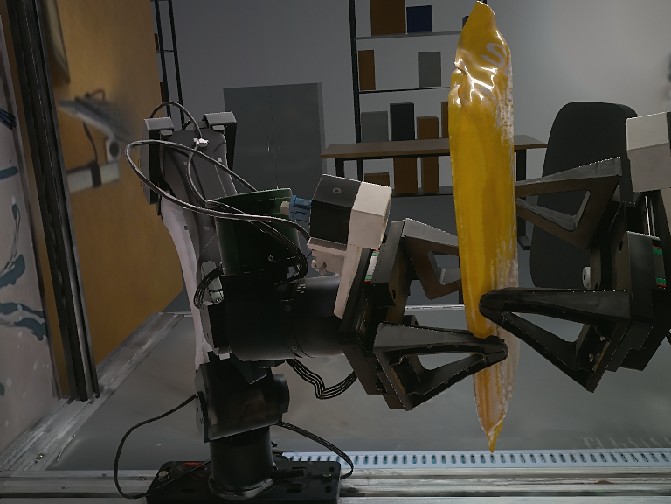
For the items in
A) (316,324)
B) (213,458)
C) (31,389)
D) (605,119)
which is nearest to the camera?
(316,324)

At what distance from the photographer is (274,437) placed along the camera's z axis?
2.864ft

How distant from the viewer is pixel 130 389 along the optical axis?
103.7 centimetres

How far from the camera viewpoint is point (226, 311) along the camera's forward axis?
20.30 inches

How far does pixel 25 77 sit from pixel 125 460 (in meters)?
0.50

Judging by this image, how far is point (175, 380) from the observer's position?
1.06 meters

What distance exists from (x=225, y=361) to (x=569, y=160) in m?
1.50

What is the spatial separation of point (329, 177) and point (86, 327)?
2.227 ft

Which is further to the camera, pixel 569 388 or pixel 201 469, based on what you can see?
pixel 569 388

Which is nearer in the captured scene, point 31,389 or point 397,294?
point 397,294

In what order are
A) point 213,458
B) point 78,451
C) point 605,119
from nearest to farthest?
point 213,458, point 78,451, point 605,119

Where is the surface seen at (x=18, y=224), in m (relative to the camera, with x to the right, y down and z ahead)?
(-0.412, -0.036, 0.900)

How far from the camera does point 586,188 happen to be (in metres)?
0.45

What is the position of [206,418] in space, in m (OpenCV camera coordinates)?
(-0.124, 0.160, 0.666)

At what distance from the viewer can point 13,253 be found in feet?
2.91

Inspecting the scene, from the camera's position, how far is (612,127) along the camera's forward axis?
1709 millimetres

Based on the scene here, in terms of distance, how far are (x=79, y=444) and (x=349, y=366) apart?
15.88 inches

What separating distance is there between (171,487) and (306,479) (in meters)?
0.14

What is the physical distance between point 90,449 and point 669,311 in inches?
28.75

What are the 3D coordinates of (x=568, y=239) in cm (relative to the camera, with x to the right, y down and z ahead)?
(16.1, -0.9, 47.8)

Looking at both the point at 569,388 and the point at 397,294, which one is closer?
the point at 397,294

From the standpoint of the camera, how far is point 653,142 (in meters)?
0.34

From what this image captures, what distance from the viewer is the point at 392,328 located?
1.424ft
